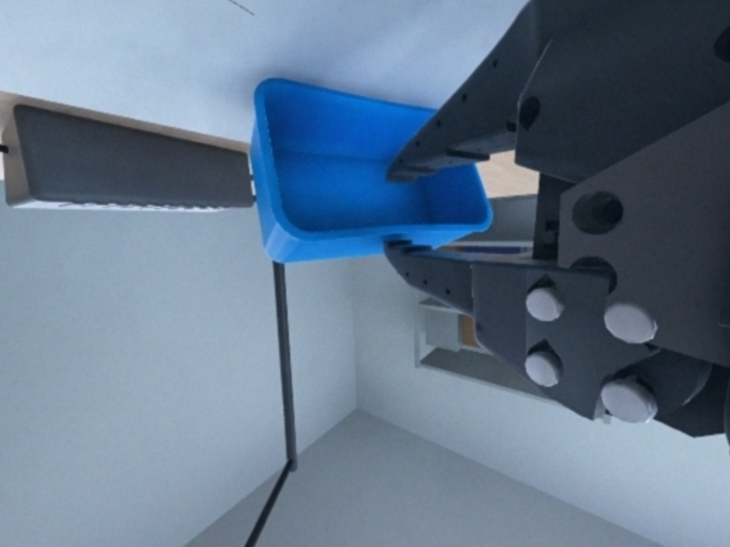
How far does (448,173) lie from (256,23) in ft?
0.35

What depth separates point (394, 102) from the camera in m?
0.13

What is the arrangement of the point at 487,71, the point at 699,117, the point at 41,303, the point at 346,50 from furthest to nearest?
the point at 41,303
the point at 346,50
the point at 487,71
the point at 699,117

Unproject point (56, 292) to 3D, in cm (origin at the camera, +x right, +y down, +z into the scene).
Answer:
(-136.0, 7.6, 124.0)

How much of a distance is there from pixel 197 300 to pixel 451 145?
195.6 centimetres

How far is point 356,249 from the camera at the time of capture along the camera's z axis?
4.78 inches

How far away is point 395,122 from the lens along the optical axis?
0.14 metres

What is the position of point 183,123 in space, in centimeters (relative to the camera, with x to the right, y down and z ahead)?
(-9.2, -7.6, 14.0)

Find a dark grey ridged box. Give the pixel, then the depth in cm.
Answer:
(56, 154), 13.0 cm

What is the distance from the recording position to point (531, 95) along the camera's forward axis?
43 millimetres

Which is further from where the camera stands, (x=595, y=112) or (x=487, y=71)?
(x=487, y=71)

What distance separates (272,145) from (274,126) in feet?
0.04

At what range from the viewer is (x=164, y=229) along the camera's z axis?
155.0cm

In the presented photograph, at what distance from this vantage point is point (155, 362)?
1579 mm

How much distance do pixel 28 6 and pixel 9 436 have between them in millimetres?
1911

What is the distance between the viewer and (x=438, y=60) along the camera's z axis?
0.322 ft

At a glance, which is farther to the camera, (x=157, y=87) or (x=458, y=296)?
(x=157, y=87)

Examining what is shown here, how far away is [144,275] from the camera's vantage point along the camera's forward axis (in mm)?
1498
